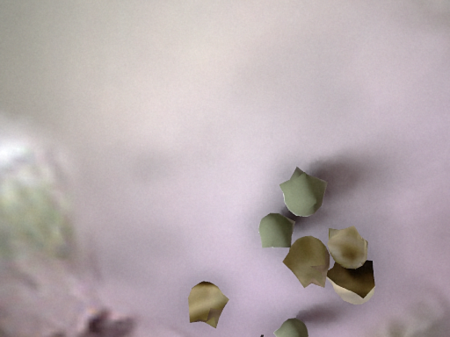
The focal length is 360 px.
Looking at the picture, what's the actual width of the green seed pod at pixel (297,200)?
~1.3 centimeters.
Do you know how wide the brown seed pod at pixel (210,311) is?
~1.2 centimeters.
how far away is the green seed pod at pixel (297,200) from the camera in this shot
~10.5 centimeters.
